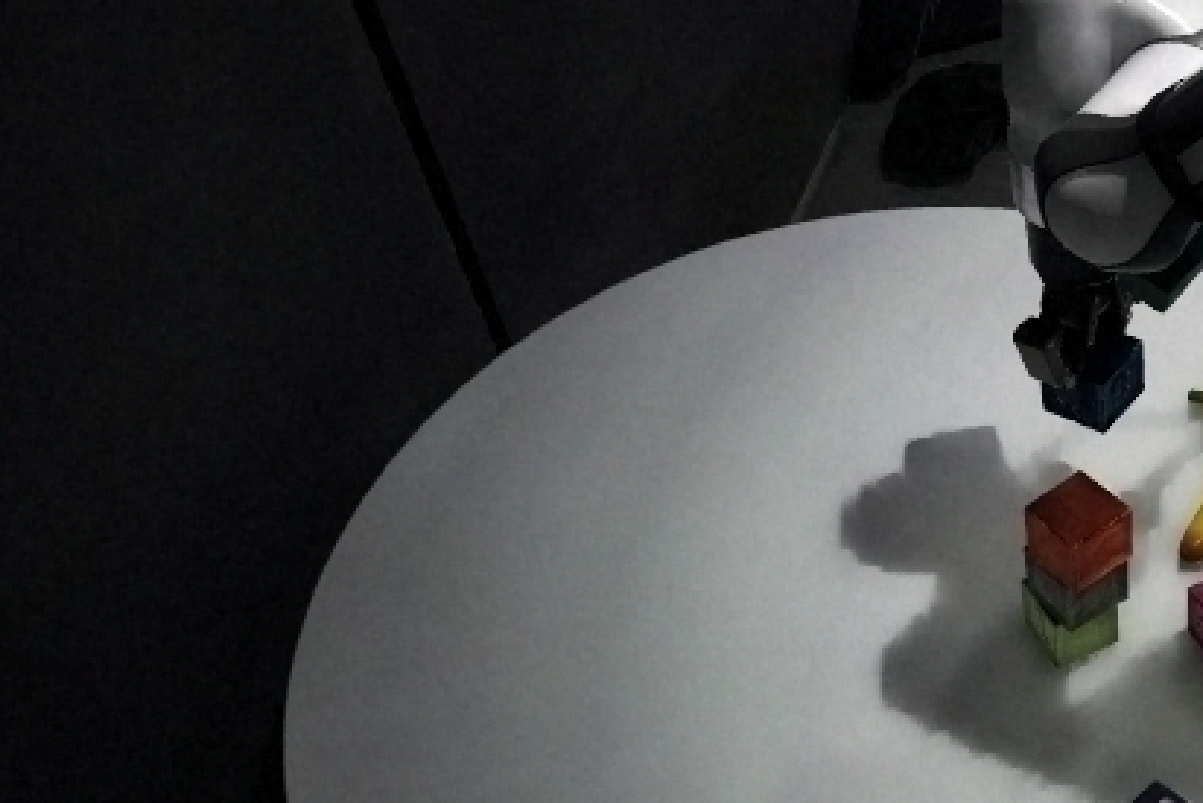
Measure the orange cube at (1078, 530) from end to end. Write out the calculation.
Actual span ≈ 7.7 cm
Opposite edges: (1036, 560), (1120, 502)
Span in the image = √((1120 − 1036)² + (560 − 502)²) = 102 px
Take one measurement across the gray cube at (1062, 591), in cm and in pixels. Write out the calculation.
Actual span ≈ 7.3 cm
Opposite edges: (1027, 586), (1126, 601)
Span in the image = √((1126 − 1027)² + (601 − 586)²) = 100 px
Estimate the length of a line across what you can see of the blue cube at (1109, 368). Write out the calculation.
Actual span ≈ 8.0 cm
Opposite edges: (1061, 417), (1139, 339)
Span in the image = √((1139 − 1061)² + (417 − 339)²) = 110 px
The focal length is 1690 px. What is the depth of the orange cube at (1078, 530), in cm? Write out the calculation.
Distance from the camera = focal length × actual span ÷ span in the image = 1690 × 7.7 ÷ 102 = 127.6 cm
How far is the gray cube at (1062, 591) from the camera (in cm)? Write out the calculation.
Distance from the camera = focal length × actual span ÷ span in the image = 1690 × 7.3 ÷ 100 = 123.4 cm
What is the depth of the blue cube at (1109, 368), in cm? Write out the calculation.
Distance from the camera = focal length × actual span ÷ span in the image = 1690 × 8.0 ÷ 110 = 122.9 cm
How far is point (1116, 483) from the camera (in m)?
1.41
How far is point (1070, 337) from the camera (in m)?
1.20
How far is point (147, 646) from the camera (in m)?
1.52
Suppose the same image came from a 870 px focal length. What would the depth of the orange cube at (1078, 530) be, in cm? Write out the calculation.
Distance from the camera = focal length × actual span ÷ span in the image = 870 × 7.7 ÷ 102 = 65.7 cm
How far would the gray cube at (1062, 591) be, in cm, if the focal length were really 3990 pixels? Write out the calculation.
Distance from the camera = focal length × actual span ÷ span in the image = 3990 × 7.3 ÷ 100 = 291.3 cm
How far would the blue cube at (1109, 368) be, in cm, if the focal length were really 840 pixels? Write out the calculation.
Distance from the camera = focal length × actual span ÷ span in the image = 840 × 8.0 ÷ 110 = 61.1 cm
